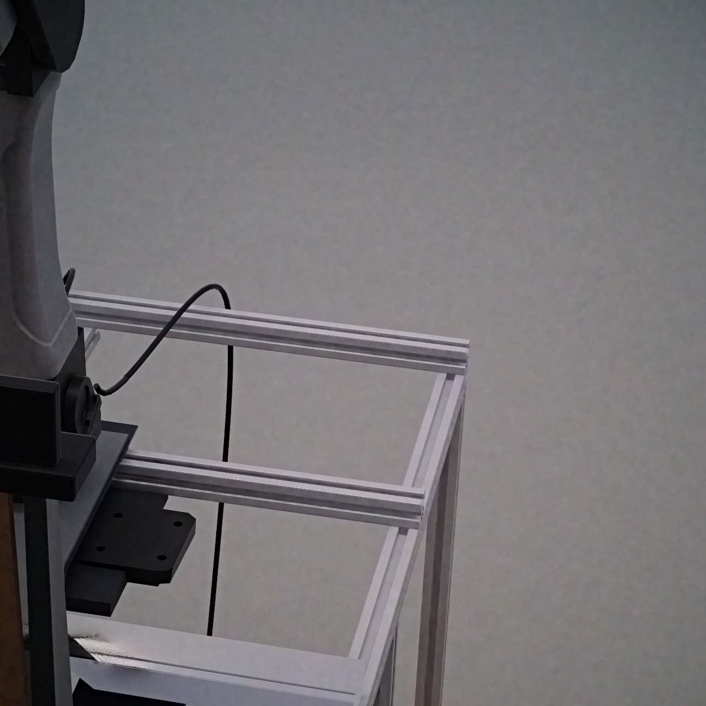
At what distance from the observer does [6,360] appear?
4.553ft

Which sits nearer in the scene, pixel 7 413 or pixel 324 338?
pixel 7 413

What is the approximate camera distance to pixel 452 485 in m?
1.750

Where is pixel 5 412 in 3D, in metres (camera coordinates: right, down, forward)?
(-0.128, 0.022, 0.862)

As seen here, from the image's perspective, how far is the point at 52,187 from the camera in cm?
136.6

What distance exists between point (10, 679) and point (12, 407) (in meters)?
0.125

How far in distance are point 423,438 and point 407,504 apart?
0.383 feet

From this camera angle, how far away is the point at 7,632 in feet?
2.988

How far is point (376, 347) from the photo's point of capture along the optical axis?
1707 mm

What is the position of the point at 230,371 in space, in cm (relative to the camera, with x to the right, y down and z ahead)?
(-9.4, 1.4, 180.9)

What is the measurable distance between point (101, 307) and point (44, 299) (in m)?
0.356

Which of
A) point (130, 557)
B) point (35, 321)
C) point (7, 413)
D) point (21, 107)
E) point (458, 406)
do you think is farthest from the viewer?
point (458, 406)

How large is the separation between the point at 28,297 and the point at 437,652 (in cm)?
59.1

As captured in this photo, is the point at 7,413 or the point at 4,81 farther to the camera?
the point at 4,81

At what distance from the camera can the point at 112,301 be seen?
1747 mm

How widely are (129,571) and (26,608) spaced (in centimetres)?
11.0

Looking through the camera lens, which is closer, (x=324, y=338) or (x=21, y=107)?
(x=21, y=107)

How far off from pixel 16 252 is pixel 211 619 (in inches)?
23.58

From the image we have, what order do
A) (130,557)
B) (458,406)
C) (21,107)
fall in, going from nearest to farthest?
1. (21,107)
2. (130,557)
3. (458,406)

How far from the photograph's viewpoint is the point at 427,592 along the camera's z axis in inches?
70.88

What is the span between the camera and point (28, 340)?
1.375 metres

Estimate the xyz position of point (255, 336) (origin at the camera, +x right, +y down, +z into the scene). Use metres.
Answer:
(-0.072, -0.012, 1.728)

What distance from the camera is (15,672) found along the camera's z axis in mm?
919
